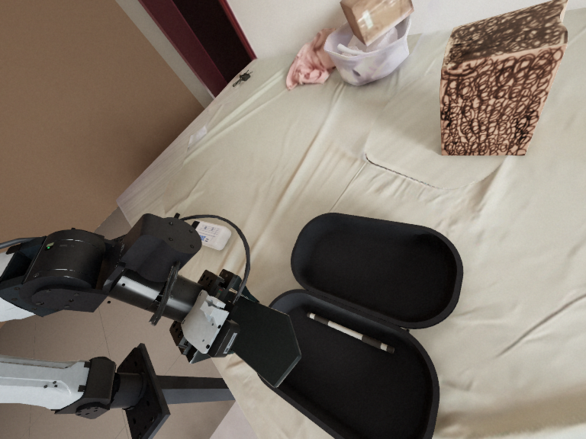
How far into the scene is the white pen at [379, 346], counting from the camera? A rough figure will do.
38 cm
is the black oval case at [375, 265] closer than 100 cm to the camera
Yes
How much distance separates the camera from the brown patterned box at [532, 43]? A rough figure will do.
33 cm
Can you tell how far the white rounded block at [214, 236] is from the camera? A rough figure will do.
68 cm
